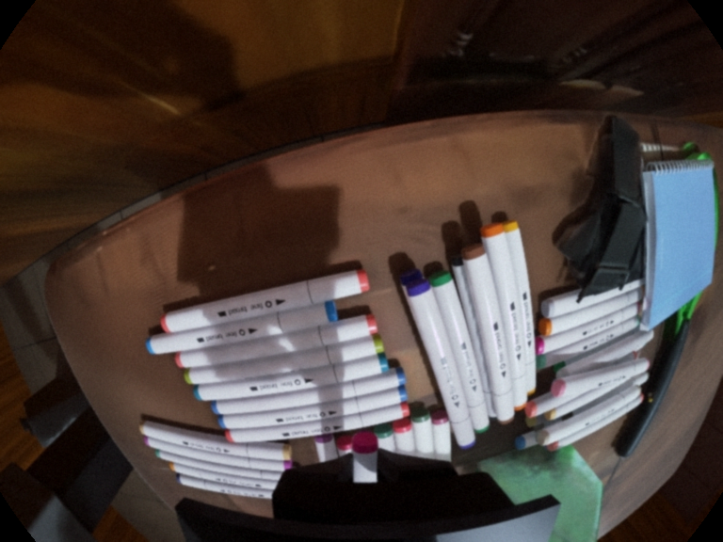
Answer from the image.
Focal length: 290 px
Please tell me whether point (426,54) or point (268,300) is farther from the camera.
A: point (426,54)
B: point (268,300)

A

Please tell me whether the blue spiral notebook near (687,222) or point (469,103) is farther from the camera.
A: point (469,103)
B: the blue spiral notebook near (687,222)

A

Please tell me whether point (367,124) or point (196,456) is farther from the camera.
A: point (196,456)
B: point (367,124)

B

Please tell me whether point (510,535) or point (474,300) is farther from the camera.
A: point (510,535)
B: point (474,300)

B

Calculate the distance from the blue spiral notebook near (687,222) to point (426,54).
A: 0.430m
B: 0.715m

A

Can you measure point (469,103) to point (510,535)?
A: 0.804m
B: 0.558m
C: 0.387m
D: 0.269m

A

